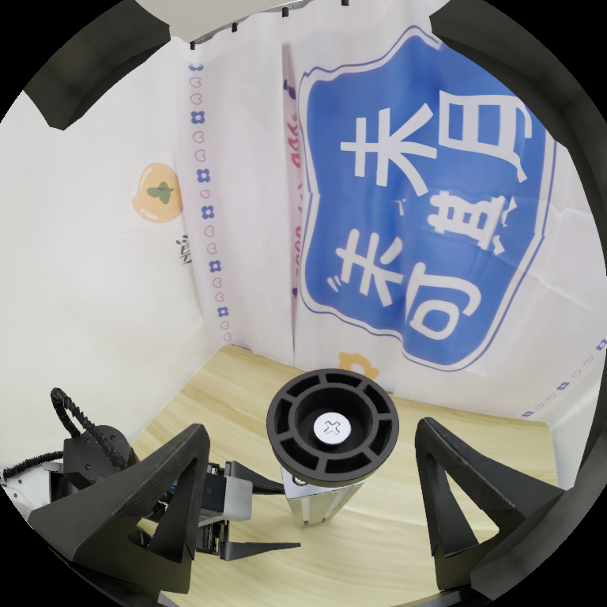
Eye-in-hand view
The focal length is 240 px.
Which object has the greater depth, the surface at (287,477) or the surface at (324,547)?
The surface at (324,547).
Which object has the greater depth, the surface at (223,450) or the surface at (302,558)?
The surface at (223,450).
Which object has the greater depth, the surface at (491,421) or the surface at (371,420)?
The surface at (491,421).
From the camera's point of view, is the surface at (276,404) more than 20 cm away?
No.
